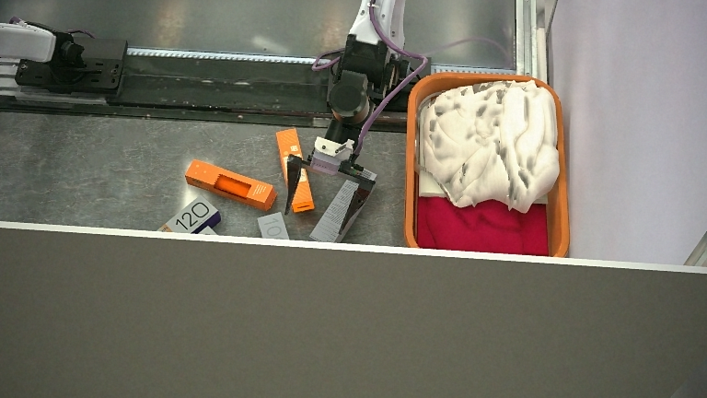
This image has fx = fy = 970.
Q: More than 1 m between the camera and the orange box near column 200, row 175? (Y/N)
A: Y
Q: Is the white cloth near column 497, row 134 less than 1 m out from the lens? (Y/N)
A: N
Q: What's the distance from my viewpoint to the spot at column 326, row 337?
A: roughly 0.83 m
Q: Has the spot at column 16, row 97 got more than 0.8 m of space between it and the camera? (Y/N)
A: Y
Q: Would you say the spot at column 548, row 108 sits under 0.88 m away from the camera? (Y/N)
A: N
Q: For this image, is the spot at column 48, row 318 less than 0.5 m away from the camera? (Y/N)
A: N
